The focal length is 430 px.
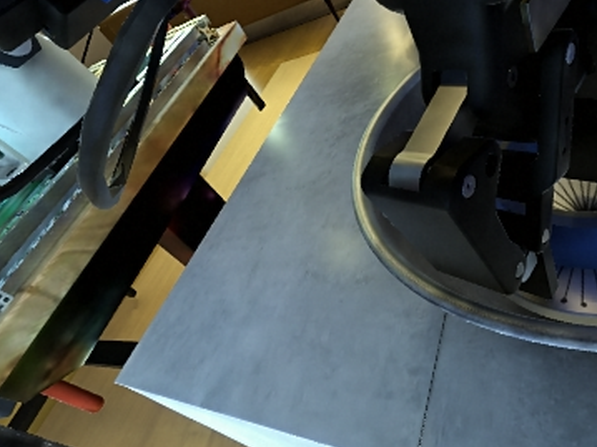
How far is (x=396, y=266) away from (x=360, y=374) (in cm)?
9.1

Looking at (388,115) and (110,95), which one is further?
(388,115)

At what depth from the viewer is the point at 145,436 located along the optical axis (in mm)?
1314

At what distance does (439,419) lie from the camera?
0.178m

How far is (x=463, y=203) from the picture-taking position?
3.56 inches

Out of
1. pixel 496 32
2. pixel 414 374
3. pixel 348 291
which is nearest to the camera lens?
pixel 496 32

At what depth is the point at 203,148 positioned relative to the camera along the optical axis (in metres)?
0.630

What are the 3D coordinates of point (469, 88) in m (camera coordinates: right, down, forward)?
(0.041, -0.032, 0.096)

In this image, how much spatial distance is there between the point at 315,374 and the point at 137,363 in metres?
0.147

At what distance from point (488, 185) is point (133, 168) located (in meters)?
0.494

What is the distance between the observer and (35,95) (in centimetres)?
48.9

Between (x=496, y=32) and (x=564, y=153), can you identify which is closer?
(x=496, y=32)

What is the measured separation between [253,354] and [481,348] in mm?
133

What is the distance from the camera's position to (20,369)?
1.387 ft

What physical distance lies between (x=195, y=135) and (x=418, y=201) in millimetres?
565

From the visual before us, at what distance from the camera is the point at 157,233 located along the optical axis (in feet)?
1.813

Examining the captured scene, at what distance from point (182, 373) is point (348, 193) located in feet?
0.534

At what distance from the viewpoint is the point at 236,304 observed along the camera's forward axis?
296 mm

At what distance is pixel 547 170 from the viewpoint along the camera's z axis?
11.4 cm

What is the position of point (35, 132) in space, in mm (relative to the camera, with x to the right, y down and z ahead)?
(-279, -99, 499)

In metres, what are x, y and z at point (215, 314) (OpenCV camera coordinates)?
(-0.055, 0.062, 0.301)

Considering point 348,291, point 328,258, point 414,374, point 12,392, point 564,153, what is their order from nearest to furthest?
1. point 564,153
2. point 414,374
3. point 348,291
4. point 328,258
5. point 12,392
